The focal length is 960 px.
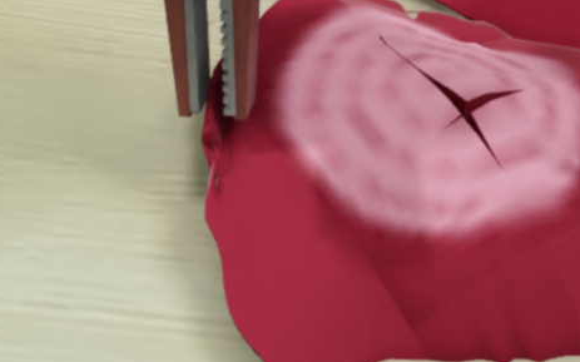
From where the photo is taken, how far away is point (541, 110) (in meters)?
0.321

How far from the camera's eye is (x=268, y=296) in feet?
0.971

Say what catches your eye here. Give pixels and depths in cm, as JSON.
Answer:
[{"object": "red fabric", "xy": [471, 127], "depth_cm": 31.1}]

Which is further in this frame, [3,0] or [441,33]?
[3,0]

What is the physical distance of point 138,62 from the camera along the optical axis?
0.388 m

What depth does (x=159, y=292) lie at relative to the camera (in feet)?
1.033

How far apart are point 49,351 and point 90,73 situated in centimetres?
12.7

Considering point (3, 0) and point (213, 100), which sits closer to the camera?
point (213, 100)

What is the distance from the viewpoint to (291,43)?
1.130 feet

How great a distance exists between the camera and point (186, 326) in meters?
0.307

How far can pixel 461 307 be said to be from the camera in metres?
0.299

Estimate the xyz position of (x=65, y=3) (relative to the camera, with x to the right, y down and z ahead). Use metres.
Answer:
(-0.095, -0.076, 0.411)

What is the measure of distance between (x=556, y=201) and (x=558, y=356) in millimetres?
50

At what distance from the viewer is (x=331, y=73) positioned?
33.1 cm

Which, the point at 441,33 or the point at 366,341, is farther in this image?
the point at 441,33

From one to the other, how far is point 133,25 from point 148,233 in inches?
4.39

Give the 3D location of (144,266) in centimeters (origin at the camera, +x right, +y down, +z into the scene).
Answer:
(-4.8, 2.8, 32.2)

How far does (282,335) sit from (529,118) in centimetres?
10.9
